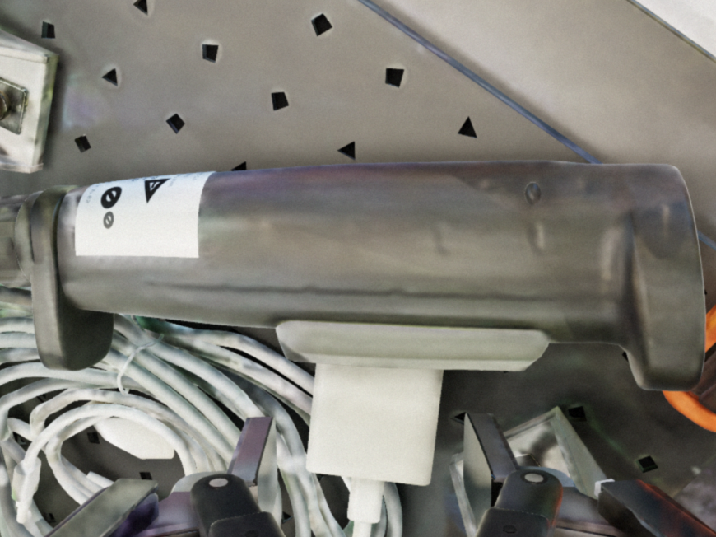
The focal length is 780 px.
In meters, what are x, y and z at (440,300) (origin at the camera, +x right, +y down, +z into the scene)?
(0.020, 0.008, 0.186)

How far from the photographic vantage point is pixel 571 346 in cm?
22.8

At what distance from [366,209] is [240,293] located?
4.0cm

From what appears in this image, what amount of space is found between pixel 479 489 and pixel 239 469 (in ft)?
0.191

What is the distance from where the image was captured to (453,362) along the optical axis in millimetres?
199

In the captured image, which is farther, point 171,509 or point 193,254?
point 193,254

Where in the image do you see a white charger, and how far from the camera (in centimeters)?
(396,408), 22.2 centimeters

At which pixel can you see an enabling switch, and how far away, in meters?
(317,252), 0.190 meters

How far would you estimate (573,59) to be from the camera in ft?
0.705

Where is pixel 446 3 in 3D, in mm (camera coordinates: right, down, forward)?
(25, -74, 220)

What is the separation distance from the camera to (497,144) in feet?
0.707

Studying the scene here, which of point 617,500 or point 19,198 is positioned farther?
point 19,198

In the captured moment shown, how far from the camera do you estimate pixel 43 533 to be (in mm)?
311

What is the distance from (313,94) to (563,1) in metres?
0.073

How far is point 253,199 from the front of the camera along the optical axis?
0.195 m

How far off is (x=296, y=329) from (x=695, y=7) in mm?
790

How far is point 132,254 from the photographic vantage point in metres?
0.203

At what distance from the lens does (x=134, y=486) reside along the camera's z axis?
159mm

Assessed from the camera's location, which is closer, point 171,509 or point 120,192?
point 171,509
